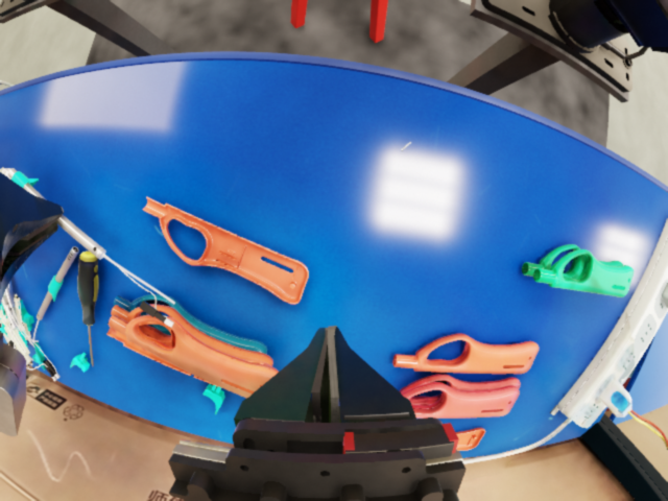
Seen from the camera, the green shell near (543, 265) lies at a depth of 236 mm.
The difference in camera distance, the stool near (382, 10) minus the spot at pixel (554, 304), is 428 mm.
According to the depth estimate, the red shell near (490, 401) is 244 mm from the camera.
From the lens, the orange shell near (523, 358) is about 251 mm away.
